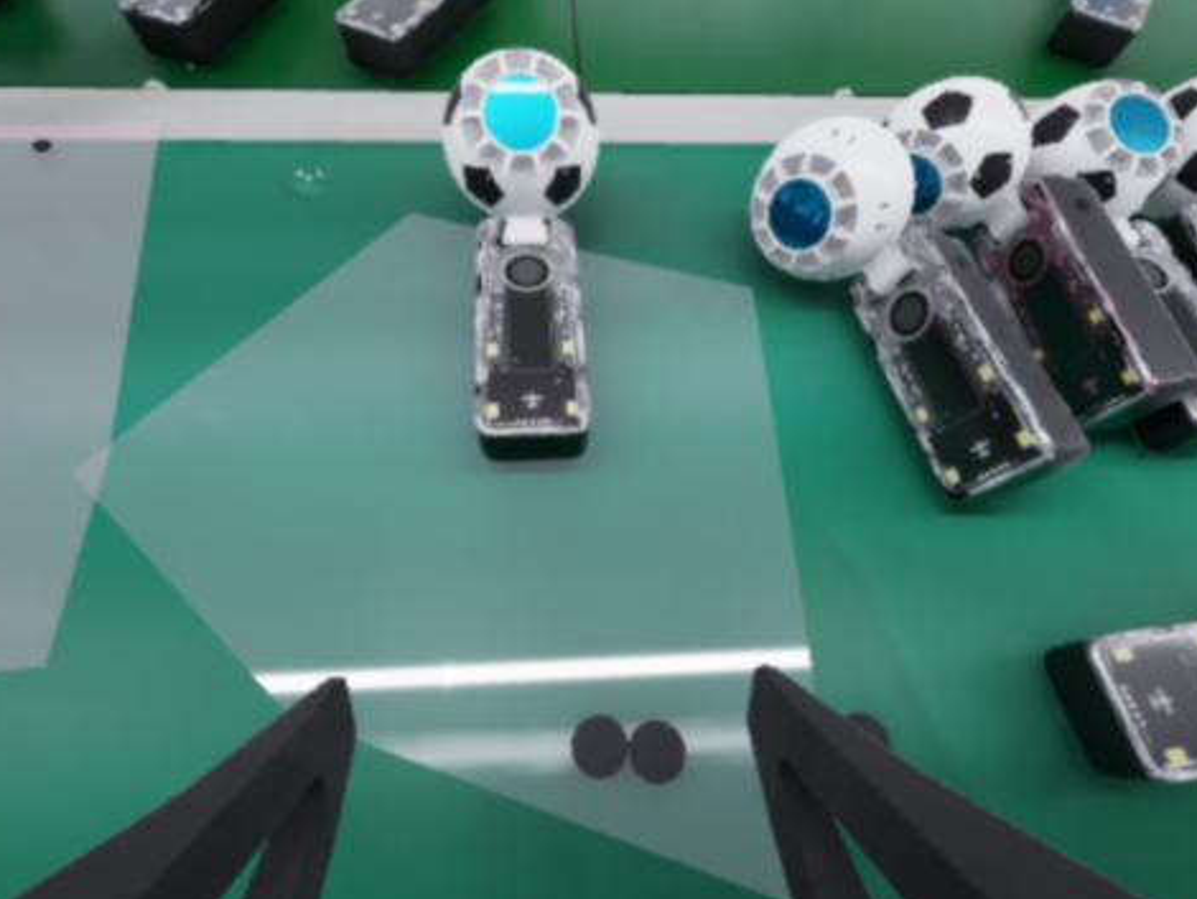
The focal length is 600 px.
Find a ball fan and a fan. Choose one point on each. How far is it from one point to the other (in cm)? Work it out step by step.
Ball fan: pixel (1170, 681), depth ≈ 18.1 cm
Fan: pixel (821, 207), depth ≈ 24.1 cm
Difference across the image ≈ 18.7 cm
Depth difference = 24.1 - 18.1 = 6.0 cm
Total distance = √(difference across the image² + depth difference²) = √(18.7² + 6.0²) = 19.6 cm
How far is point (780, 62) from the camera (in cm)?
37.0
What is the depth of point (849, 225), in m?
0.241
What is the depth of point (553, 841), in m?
0.179
